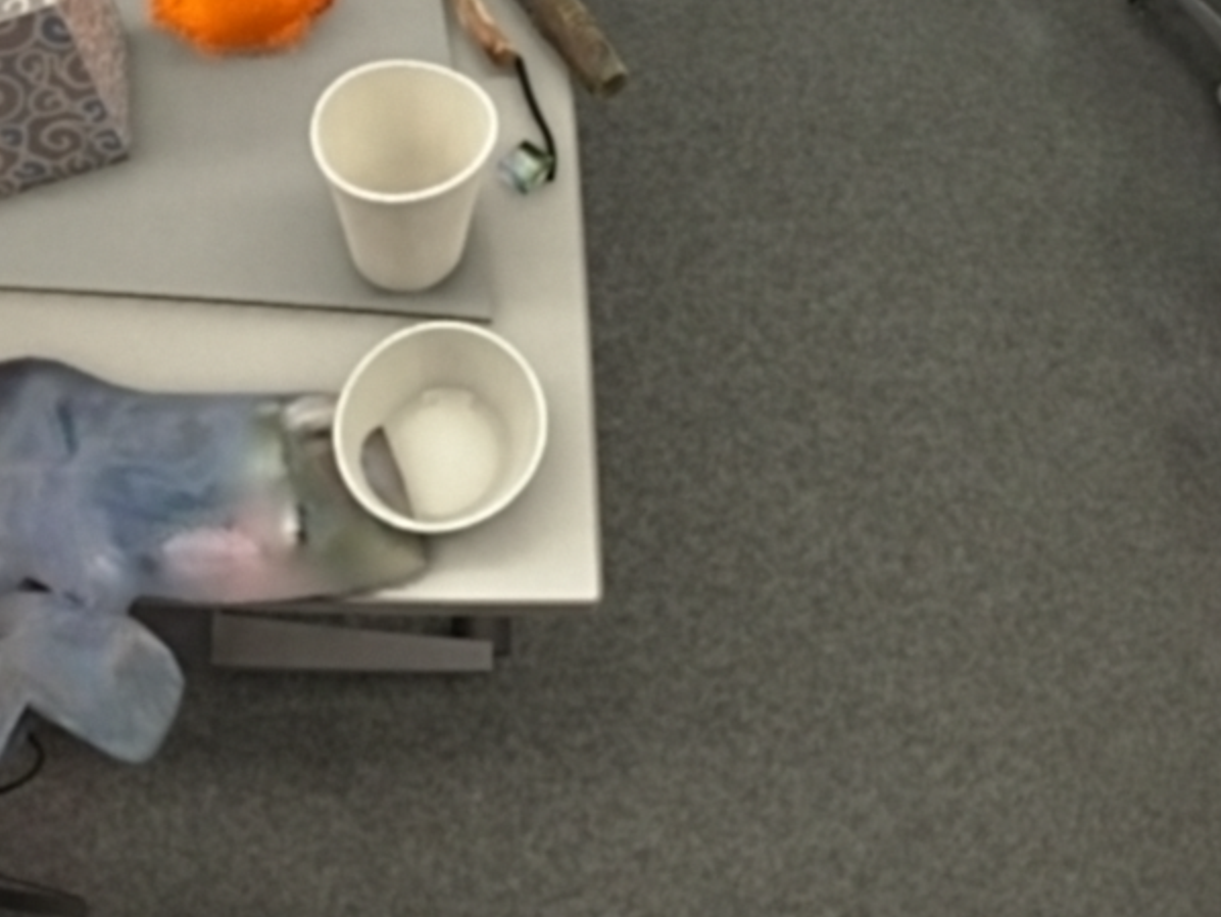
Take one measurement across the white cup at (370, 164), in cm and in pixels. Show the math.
Real size ≈ 7.4 cm
Endpoints: (312, 147), (475, 196)
Apparent size = √((475 − 312)² + (196 − 147)²) = 170 px
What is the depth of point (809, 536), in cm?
117.3
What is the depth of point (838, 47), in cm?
151.0
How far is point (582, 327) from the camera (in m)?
0.456
